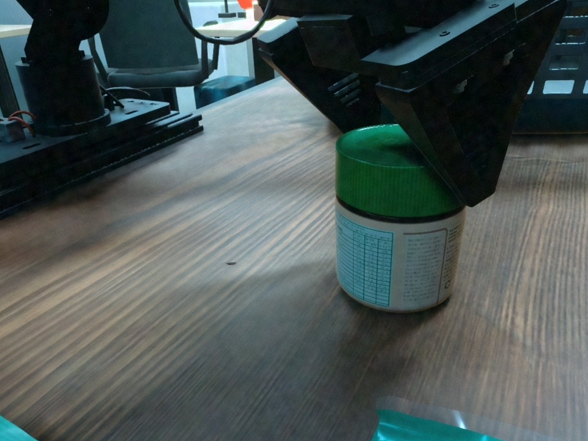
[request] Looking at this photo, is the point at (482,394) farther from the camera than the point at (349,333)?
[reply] no
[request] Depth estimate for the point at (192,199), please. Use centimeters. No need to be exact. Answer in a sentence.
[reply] The distance from the camera to the point at (192,199) comes out to 39 centimeters.
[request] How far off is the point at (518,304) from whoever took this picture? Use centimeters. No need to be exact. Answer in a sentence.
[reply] The camera sees the point at (518,304) at a depth of 25 centimeters.
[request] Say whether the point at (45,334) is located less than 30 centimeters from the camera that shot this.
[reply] yes
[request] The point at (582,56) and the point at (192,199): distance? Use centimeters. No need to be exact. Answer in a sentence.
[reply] The actual distance between the point at (582,56) and the point at (192,199) is close to 37 centimeters.
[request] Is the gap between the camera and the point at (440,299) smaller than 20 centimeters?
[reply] no
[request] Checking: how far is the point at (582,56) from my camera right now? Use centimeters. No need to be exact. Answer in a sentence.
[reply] The range from the camera to the point at (582,56) is 43 centimeters.
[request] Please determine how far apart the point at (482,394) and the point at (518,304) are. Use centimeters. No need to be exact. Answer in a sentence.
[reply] The distance from the point at (482,394) to the point at (518,304) is 7 centimeters.
